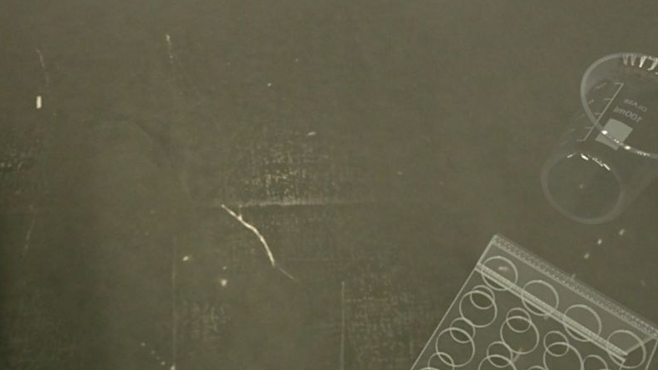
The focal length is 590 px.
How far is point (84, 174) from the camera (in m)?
0.289
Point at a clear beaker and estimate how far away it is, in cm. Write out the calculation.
Position in the image: (598, 161)
Endpoints: (580, 86), (653, 178)
Span in pixels = sqrt((653 - 580)**2 + (178 - 86)**2) = 117 px
Physical span ~ 5.3 cm
Distance from the camera = focal length * physical span / span in pixels = 590 * 5.3 / 117 = 26.7 cm
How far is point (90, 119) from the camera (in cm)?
30.5
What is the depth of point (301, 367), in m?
0.251
